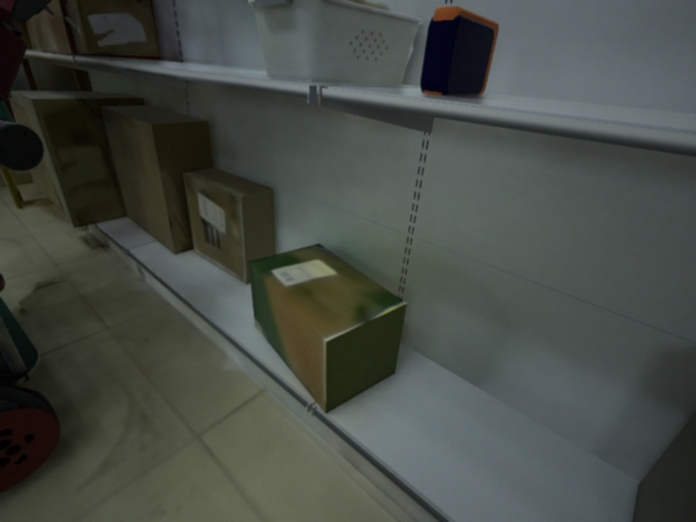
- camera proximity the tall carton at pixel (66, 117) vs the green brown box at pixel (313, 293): the green brown box
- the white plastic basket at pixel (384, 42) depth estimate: 55 cm
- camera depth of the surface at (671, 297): 50 cm
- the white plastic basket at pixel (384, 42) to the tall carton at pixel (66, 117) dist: 120 cm
